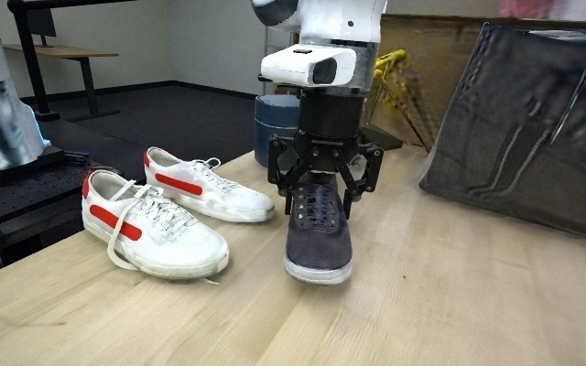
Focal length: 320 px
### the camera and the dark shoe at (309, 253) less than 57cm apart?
Yes

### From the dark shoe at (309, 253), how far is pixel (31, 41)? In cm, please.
102.2cm

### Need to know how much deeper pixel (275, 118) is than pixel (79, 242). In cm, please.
22.1cm

